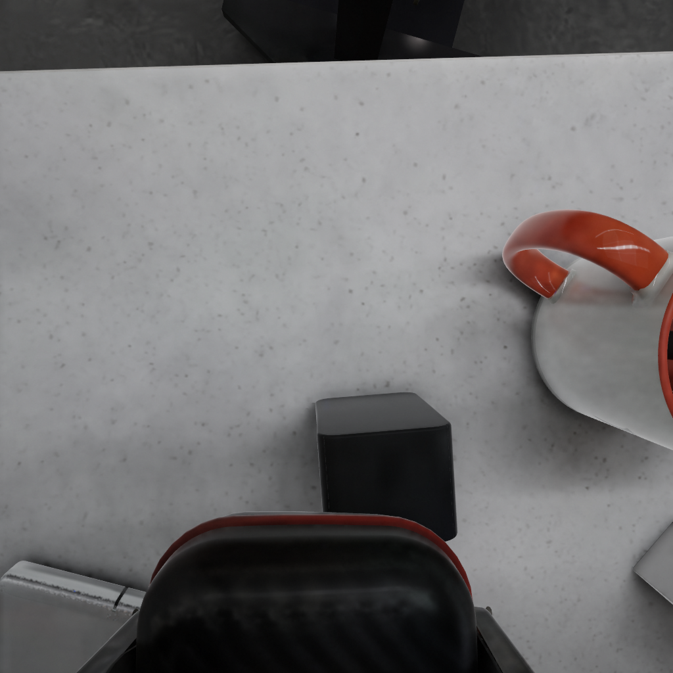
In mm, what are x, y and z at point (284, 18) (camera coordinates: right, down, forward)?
(-96, -590, 996)

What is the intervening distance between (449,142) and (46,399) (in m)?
0.222

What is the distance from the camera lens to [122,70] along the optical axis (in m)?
0.243

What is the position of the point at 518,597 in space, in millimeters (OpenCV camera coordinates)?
(90, 129, 265)

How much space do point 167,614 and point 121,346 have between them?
0.551 ft

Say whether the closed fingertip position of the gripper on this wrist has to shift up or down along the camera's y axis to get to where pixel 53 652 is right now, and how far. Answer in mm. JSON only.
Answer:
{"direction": "down", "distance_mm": 58}

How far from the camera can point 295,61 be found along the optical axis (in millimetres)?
1001

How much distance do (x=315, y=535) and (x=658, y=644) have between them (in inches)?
10.05

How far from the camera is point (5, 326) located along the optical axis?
24.7 cm

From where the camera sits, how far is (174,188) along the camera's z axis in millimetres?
247

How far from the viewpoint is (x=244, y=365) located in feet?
0.830

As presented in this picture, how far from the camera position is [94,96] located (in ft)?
0.798

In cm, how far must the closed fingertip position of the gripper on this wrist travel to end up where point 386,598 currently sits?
5.2

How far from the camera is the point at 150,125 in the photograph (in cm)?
24.5

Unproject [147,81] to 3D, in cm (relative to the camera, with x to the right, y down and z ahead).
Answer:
(-8.6, -11.6, 24.4)

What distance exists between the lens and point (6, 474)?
251mm

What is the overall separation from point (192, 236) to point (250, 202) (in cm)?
3.1

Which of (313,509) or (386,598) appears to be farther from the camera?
(313,509)

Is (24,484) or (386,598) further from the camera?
(24,484)

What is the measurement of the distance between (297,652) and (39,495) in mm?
200

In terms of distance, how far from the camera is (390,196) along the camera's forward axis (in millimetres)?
252

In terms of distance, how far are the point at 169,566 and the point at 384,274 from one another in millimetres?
172

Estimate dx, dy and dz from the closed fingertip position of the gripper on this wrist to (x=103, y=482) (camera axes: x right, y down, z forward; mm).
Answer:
(-104, -12, 109)

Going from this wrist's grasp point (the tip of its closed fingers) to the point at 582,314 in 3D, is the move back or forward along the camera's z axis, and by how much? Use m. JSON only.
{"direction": "forward", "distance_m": 0.067}

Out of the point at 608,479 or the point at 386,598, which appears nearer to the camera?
the point at 386,598
